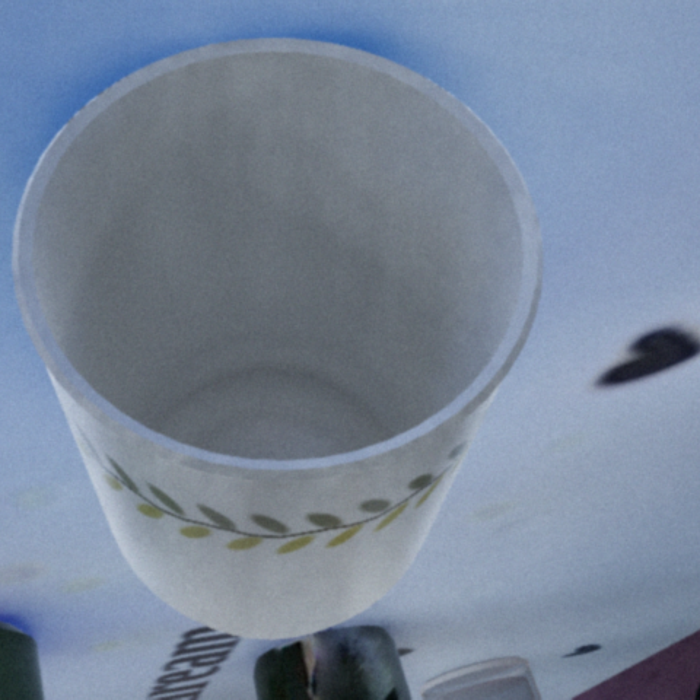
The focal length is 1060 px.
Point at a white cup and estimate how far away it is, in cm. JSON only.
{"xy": [344, 285], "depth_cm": 18.7}
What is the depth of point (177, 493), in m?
0.124
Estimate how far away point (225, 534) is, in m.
0.132
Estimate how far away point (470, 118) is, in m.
0.136
